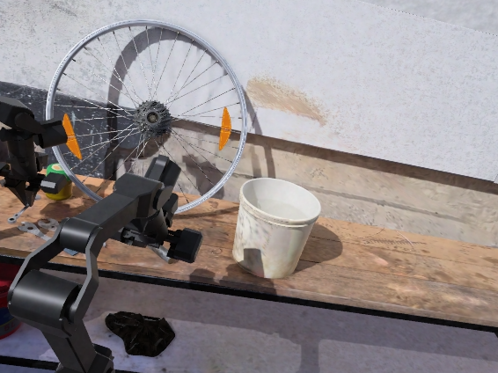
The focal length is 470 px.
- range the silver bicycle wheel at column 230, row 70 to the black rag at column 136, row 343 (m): 0.89
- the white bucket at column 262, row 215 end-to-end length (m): 0.29
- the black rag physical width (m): 0.20
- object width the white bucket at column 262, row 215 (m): 0.20
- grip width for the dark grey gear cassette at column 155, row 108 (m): 0.11
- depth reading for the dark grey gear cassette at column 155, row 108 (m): 1.32
